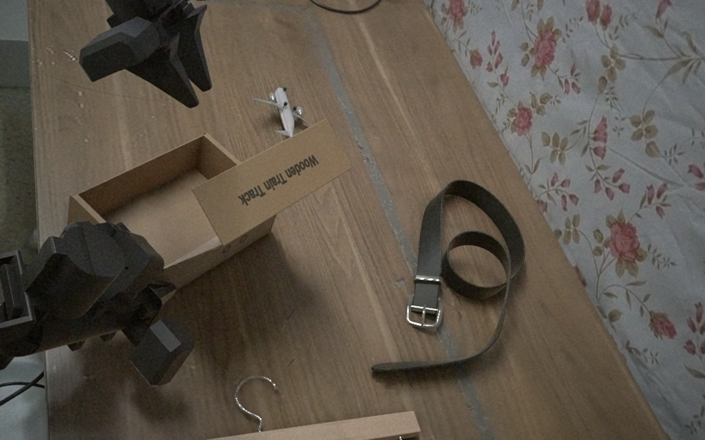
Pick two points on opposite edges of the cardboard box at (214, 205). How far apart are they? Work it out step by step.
Real size ~ 15.7 cm
Opposite edges: (185, 143), (236, 252)
Size in the image = sqrt((236 - 185)**2 + (252 - 143)**2) = 120 px
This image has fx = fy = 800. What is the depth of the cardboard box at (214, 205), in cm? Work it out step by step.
Depth = focal length * real size / size in the image = 800 * 15.7 / 120 = 104.7 cm
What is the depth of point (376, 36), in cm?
143.3
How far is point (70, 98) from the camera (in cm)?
108.5
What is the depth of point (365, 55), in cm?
137.9
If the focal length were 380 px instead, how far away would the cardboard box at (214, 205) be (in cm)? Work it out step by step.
Depth = focal length * real size / size in the image = 380 * 15.7 / 120 = 49.7 cm
